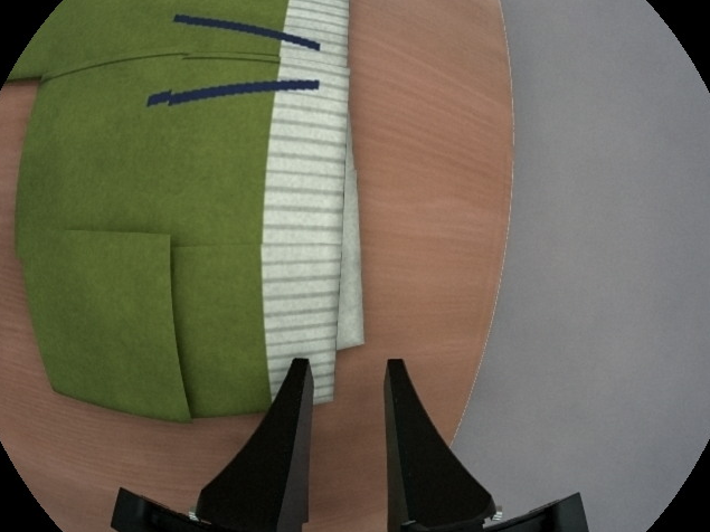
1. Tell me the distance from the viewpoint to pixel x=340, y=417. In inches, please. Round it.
5 inches
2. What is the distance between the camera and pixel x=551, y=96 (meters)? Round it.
0.13 meters
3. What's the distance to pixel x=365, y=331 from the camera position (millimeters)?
134 millimeters
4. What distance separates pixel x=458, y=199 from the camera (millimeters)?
146 millimeters
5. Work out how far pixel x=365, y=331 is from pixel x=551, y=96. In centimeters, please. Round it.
20 centimeters
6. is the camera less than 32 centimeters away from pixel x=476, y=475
yes
